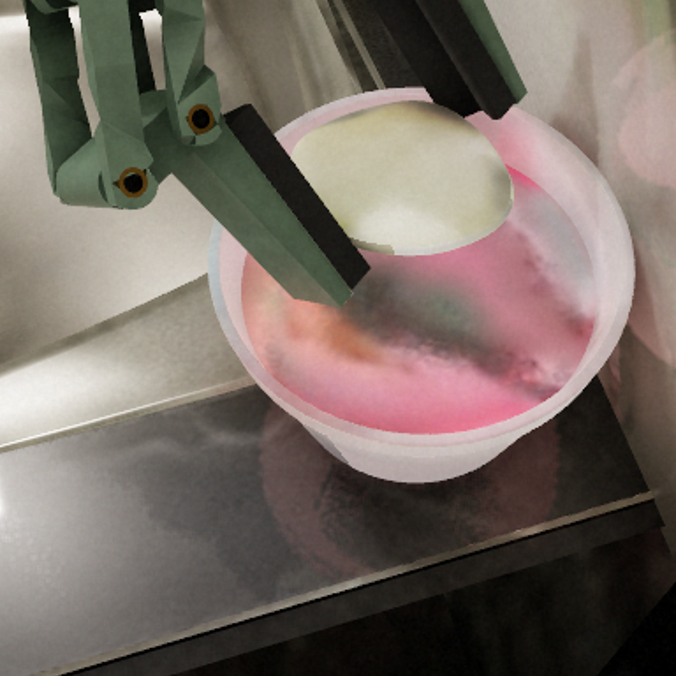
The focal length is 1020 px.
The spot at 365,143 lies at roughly 25.8 cm from the camera.
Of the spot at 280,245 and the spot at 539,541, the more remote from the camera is the spot at 539,541.
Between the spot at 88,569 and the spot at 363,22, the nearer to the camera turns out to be the spot at 88,569.
